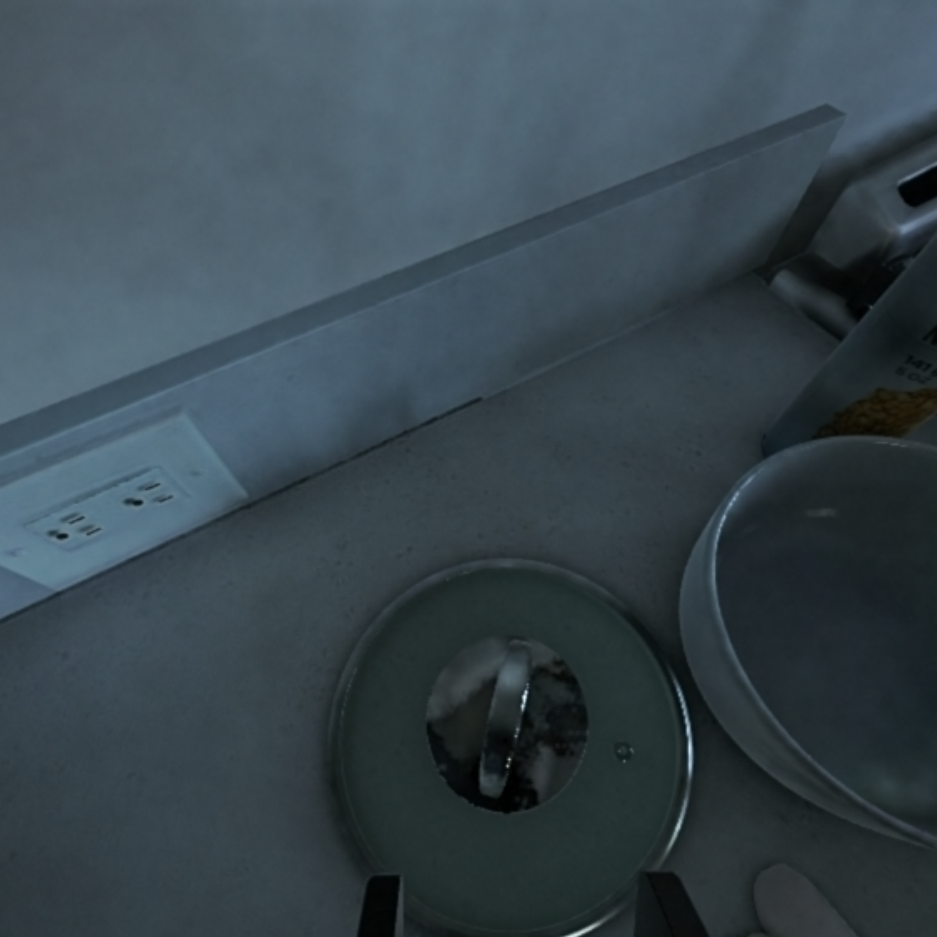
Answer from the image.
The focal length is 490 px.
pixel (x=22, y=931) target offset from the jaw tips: left: 20.5 cm / down: 12.8 cm / forward: 9.3 cm
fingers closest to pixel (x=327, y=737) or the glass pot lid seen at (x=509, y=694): the glass pot lid seen at (x=509, y=694)
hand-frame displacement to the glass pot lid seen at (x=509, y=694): right: 0.9 cm / down: 1.3 cm / forward: 9.6 cm
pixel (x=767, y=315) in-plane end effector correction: right: 22.7 cm / up: 17.2 cm
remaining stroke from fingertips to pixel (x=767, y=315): 32.0 cm
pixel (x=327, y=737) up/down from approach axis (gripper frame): down: 6.4 cm
